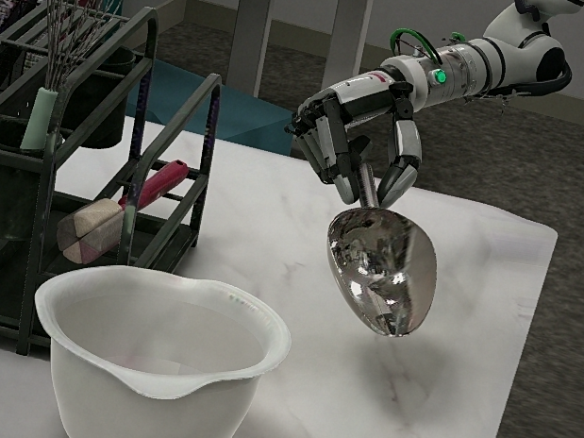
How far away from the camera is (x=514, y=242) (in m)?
2.071

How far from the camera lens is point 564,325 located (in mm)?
3635

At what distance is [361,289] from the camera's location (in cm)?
164.7

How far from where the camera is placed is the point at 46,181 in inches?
59.95

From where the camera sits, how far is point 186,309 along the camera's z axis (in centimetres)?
150.0

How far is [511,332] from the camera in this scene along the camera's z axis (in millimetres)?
1826

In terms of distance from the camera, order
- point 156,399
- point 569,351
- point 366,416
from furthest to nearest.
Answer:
point 569,351, point 366,416, point 156,399

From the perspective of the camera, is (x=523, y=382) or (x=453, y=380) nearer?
(x=453, y=380)

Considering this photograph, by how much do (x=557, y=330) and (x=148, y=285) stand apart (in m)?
2.215

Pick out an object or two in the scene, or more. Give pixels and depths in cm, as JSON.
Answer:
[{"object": "white mixing bowl", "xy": [203, 336], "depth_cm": 149.9}, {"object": "silver metal utensil", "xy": [386, 284], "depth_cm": 166.6}, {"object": "whisk", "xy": [35, 122], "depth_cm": 156.4}, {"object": "pink-handled brush", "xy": [89, 223], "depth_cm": 157.8}]

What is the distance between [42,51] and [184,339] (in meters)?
0.301

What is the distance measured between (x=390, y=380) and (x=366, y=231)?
0.485ft

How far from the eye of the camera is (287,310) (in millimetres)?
1779

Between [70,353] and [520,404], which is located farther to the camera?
[520,404]

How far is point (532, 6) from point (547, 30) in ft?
0.144

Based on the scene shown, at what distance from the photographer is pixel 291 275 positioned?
186.3 cm

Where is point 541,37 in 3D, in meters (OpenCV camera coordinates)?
(0.275, -0.201, 1.899)

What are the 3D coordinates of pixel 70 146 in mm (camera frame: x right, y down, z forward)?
(-202, -66, 1567)
